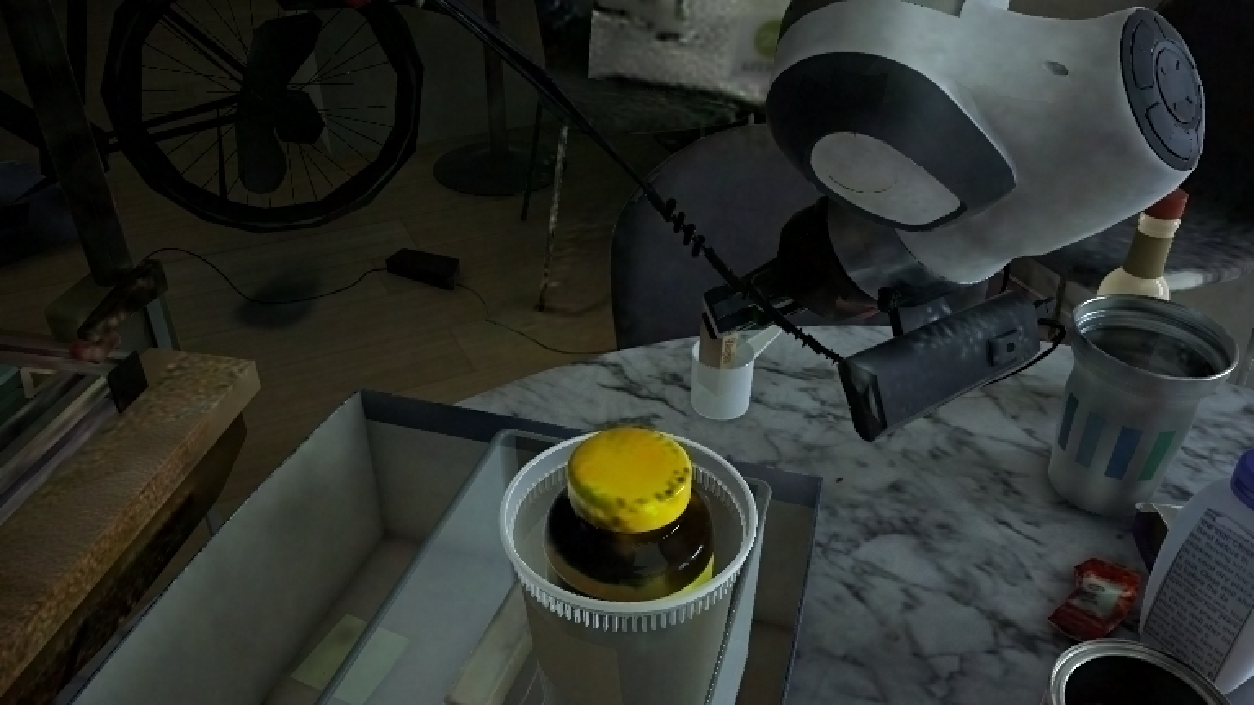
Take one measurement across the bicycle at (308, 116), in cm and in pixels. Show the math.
Physical size ≈ 70.2 cm
Edge pixels: (109, 116), (419, 116)
Apparent size = 419 - 109 = 310 px
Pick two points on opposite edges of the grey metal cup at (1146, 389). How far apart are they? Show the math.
Physical size ≈ 14.3 cm
Edge pixels: (1128, 515), (1160, 298)
Apparent size = √((1160 - 1128)² + (515 - 298)²) = 219 px
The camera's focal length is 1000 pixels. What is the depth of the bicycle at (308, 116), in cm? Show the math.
Depth = focal length × physical size / apparent size = 1000 × 70.2 / 310 = 226.5 cm
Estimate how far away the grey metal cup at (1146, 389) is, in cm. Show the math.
Depth = focal length × physical size / apparent size = 1000 × 14.3 / 219 = 65.3 cm
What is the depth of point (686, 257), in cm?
112.5
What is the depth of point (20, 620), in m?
0.621
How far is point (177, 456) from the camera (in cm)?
76.2
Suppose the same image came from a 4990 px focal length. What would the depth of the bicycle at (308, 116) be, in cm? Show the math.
Depth = focal length × physical size / apparent size = 4990 × 70.2 / 310 = 1130.0 cm
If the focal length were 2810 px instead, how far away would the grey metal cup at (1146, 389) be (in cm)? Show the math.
Depth = focal length × physical size / apparent size = 2810 × 14.3 / 219 = 183.5 cm
